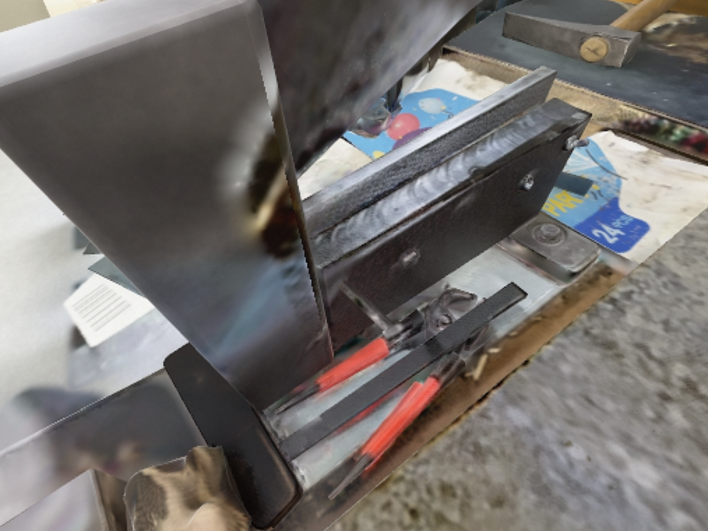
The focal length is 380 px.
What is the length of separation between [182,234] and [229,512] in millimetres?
129

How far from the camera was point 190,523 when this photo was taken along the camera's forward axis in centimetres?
15.1

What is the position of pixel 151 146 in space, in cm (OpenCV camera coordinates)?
(-4.4, -2.6, 8.3)

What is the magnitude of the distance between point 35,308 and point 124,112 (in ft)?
1.039

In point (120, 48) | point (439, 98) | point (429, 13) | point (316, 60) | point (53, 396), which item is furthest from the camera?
point (439, 98)

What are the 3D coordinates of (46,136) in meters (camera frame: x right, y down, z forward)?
(-0.056, -0.024, 0.070)

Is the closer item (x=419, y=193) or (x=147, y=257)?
(x=147, y=257)

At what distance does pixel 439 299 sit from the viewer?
0.837 ft

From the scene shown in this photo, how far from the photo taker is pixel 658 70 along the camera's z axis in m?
0.389

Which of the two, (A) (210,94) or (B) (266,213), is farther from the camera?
(B) (266,213)

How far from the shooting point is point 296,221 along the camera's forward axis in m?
0.129

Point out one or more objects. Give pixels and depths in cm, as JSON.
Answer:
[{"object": "grey sheet metal shear", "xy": [143, 147], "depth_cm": 8.2}, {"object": "red handled cutters", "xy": [436, 384], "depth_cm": 22.0}, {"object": "hammer", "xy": [569, 41], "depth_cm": 41.9}, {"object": "small flat file", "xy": [478, 316], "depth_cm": 23.4}]

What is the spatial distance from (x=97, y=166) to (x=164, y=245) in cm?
2.7

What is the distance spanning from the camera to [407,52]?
0.558 feet

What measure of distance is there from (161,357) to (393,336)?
189 millimetres

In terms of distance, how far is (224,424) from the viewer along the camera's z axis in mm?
224

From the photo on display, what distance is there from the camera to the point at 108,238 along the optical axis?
0.091m

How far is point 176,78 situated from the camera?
78mm
